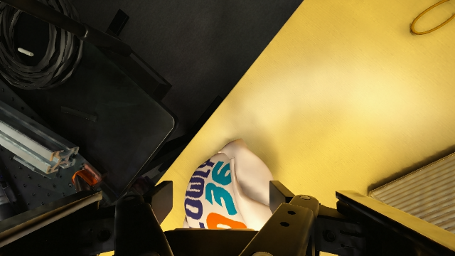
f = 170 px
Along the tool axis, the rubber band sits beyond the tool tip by 5cm.
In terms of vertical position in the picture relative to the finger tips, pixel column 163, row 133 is further up.
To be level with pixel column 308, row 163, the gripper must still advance 10cm.
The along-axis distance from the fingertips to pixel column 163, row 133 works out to 13cm.
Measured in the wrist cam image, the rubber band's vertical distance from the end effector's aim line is 18cm up.
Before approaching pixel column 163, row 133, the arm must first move 10cm to the left and 5cm up.
